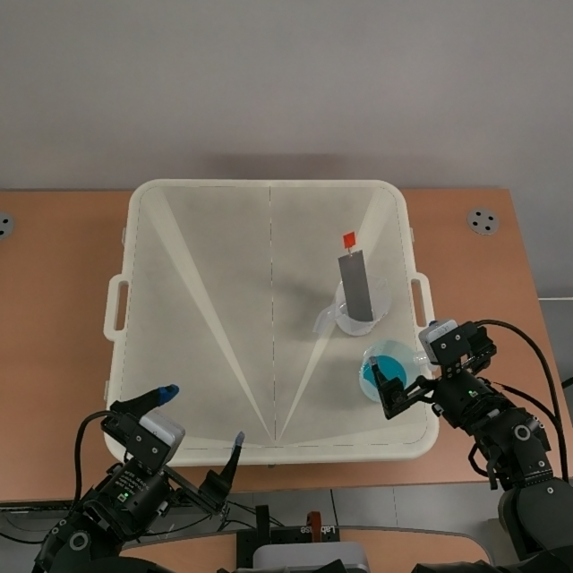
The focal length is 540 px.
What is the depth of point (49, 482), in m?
1.035
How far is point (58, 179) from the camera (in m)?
1.312
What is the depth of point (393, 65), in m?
1.042
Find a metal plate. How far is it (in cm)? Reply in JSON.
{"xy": [350, 275], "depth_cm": 89.8}
